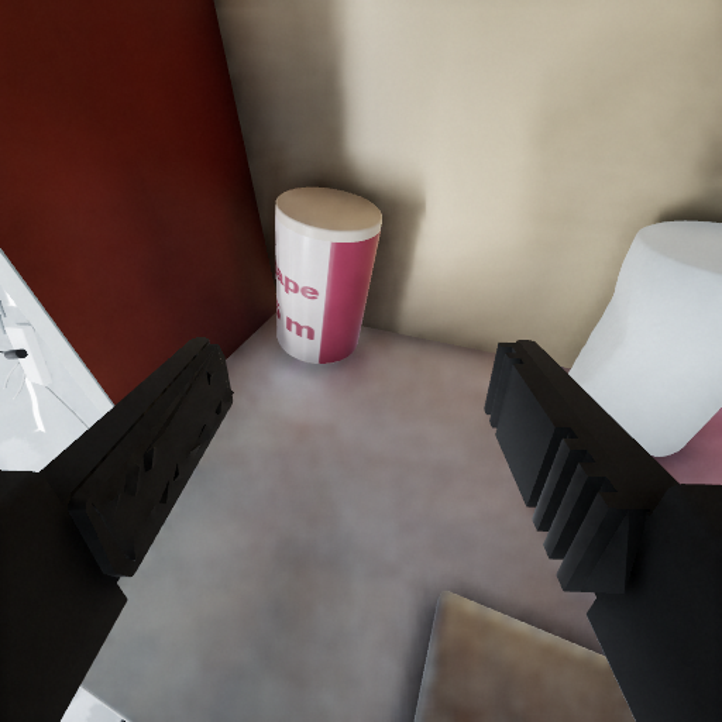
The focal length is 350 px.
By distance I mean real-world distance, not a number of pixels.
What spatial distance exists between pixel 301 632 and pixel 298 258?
112 mm

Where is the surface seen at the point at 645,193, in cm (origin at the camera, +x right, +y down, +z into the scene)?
(9.0, -5.3, 11.0)

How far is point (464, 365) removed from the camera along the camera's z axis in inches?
6.29

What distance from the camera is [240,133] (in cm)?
14.5

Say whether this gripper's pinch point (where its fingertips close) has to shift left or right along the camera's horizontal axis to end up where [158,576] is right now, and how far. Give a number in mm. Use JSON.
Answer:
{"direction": "left", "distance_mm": 56}

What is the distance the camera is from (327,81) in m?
0.12

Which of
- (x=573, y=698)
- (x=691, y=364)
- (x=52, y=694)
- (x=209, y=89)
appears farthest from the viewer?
(x=209, y=89)

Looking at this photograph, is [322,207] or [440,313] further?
[440,313]

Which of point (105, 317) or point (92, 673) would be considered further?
point (105, 317)

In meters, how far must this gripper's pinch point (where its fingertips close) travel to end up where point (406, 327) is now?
0.11

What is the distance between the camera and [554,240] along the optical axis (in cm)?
12.7

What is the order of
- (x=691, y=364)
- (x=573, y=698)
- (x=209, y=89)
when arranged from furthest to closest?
(x=209, y=89)
(x=691, y=364)
(x=573, y=698)

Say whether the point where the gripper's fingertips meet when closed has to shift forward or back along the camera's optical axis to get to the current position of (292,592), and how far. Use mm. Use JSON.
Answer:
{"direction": "forward", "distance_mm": 22}

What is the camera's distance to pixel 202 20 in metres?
0.12

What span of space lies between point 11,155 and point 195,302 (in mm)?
67

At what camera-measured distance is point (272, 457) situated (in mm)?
125

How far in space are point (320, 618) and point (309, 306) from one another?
101 millimetres

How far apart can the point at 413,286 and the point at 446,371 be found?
42 millimetres

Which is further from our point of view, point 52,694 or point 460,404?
point 460,404

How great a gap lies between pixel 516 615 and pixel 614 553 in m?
0.07

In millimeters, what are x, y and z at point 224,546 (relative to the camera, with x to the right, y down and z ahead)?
(-40, 55, 102)

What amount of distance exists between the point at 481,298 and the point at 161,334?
0.430 feet

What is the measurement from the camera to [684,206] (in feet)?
0.35

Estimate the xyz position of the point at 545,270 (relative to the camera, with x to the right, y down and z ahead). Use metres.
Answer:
(0.072, -0.035, 0.135)

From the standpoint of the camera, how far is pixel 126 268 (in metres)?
0.11

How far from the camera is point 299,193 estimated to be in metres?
0.13

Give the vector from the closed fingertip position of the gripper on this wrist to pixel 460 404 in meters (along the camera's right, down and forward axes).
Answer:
(0.041, 0.015, 0.071)
